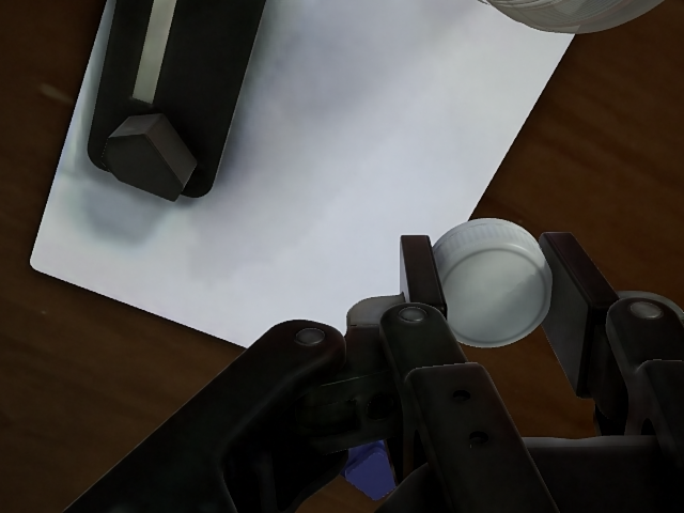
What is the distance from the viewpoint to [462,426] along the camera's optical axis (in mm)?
91

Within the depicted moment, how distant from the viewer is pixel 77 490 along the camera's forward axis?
1.492 ft

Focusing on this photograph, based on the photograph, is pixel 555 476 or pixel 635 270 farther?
pixel 635 270

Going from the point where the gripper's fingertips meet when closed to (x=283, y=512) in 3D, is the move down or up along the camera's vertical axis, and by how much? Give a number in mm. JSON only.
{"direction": "down", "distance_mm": 38}

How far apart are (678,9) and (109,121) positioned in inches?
10.54

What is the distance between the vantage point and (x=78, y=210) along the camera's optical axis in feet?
1.190

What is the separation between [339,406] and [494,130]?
0.251 meters

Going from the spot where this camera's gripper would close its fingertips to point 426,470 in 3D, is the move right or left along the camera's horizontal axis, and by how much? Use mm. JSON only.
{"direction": "left", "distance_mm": 22}

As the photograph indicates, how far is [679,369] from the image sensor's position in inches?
3.95

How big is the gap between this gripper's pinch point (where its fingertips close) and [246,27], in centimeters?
18.9

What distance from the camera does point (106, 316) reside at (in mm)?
399

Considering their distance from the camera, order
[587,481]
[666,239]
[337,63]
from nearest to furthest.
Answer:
[587,481], [337,63], [666,239]

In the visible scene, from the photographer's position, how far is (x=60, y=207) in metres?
0.362

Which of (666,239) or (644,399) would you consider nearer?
(644,399)

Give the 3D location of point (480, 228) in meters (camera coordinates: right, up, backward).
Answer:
(0.031, 0.006, -0.158)

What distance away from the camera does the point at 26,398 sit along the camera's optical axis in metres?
0.423

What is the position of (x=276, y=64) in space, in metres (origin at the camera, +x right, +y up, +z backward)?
(-0.031, 0.089, -0.332)

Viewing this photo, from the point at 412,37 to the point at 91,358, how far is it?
0.252 metres

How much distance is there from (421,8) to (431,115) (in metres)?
0.050

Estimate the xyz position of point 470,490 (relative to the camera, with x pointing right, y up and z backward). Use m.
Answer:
(0.015, -0.026, -0.080)

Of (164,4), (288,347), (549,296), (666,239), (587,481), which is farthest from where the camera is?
(666,239)

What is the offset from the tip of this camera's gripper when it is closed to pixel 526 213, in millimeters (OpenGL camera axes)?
(63, 26, -203)

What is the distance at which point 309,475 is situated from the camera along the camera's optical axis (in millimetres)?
123

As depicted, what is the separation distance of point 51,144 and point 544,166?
248 millimetres

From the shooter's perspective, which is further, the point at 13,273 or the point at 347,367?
the point at 13,273

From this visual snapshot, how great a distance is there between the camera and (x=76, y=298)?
394mm

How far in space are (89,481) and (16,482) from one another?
46 mm
